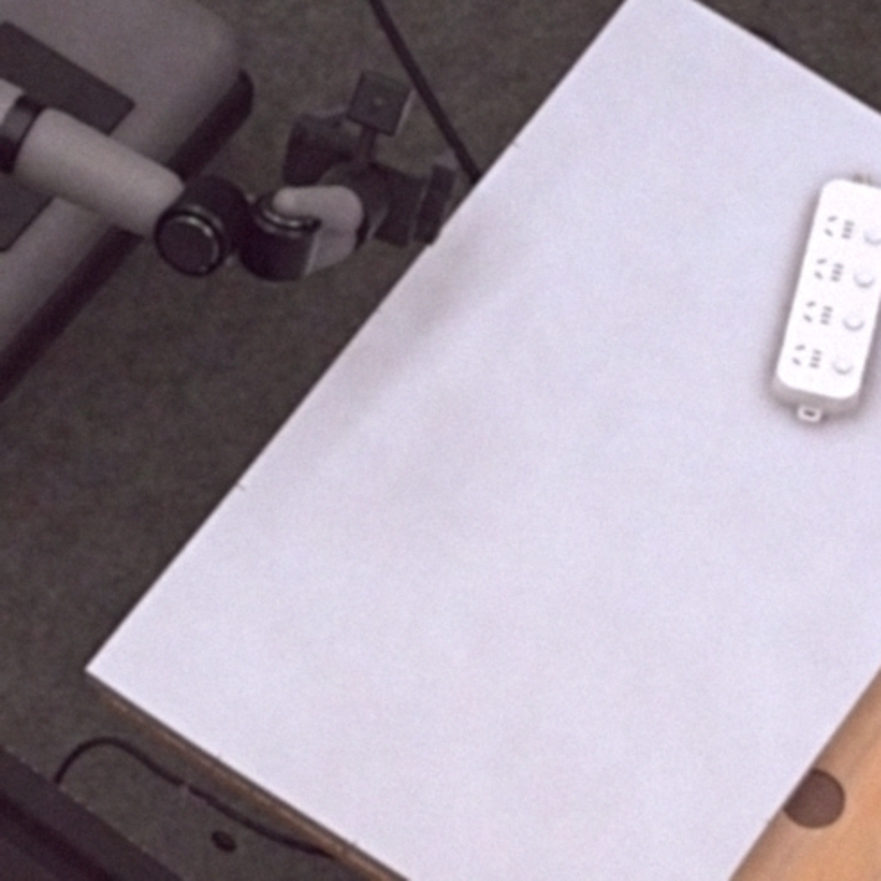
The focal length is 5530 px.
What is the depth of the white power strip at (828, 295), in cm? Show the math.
Actual span ≈ 6.9 cm
Edge pixels: (796, 288), (878, 308)
Apparent span = √((878 - 796)² + (308 - 288)²) = 84 px
Depth = focal length × actual span / apparent span = 5530 × 6.9 / 84 = 454.2 cm
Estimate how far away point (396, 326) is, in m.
4.452
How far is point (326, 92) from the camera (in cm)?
532.2
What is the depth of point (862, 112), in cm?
460.0
